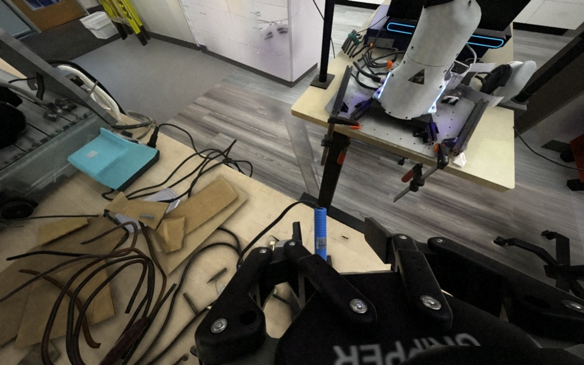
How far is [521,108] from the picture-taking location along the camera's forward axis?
0.592m

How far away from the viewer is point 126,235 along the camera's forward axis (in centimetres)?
40.2

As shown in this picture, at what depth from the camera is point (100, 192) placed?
18.45 inches

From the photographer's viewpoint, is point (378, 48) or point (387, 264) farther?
point (378, 48)

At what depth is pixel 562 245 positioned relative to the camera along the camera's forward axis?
110.6 centimetres

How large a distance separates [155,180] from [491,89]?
1047mm

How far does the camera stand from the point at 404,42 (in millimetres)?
778

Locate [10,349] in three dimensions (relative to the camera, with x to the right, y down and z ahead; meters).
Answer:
(-0.485, 0.287, 0.310)

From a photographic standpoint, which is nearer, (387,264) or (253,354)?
(253,354)

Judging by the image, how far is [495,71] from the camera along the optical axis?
0.597m

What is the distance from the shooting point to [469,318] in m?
0.063

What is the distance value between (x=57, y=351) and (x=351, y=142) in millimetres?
1891

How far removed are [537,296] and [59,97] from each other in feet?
2.939

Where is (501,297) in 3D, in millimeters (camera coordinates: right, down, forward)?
(102, 56, 88)

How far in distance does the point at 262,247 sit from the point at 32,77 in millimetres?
787

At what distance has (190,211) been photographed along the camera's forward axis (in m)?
0.403

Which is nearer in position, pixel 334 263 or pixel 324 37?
pixel 334 263
